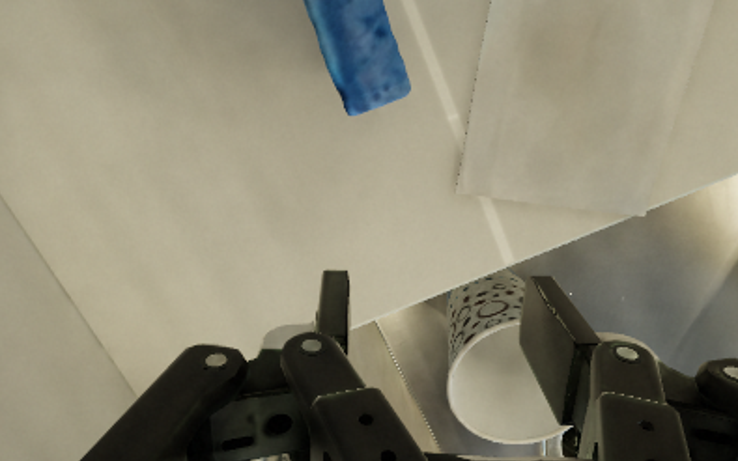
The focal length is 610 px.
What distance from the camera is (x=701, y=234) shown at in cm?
45.5

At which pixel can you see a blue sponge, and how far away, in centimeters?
[361,21], 16.2 centimeters

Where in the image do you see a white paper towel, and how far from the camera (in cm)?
[565, 6], 23.6 cm

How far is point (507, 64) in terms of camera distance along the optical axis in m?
0.243

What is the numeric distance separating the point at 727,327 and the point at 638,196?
0.954ft

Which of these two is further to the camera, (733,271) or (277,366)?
(733,271)

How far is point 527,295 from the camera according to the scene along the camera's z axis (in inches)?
6.53

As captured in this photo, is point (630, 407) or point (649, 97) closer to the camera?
point (630, 407)

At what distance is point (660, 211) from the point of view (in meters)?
0.447

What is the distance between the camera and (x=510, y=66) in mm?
243

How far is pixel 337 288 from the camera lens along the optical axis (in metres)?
0.153

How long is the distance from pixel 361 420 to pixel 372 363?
1.018 ft

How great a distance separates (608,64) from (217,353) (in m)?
0.198

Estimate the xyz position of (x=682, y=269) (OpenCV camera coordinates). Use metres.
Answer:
(0.232, 0.029, 0.466)

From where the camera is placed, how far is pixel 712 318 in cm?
48.3

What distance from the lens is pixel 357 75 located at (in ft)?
0.561

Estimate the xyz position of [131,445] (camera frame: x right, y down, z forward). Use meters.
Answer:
(-0.037, 0.033, 0.093)

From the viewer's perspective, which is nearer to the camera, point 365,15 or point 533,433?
point 365,15

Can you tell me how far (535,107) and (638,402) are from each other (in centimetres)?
16.7
